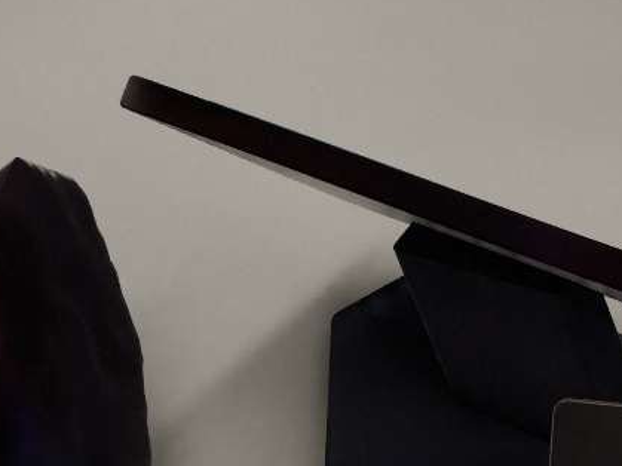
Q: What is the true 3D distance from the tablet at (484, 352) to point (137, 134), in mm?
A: 293 millimeters.
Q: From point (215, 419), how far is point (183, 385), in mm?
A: 28 millimeters.
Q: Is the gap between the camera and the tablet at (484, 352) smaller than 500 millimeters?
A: No.
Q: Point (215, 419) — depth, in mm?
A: 1129 millimeters.
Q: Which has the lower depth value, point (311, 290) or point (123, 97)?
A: Point (123, 97).
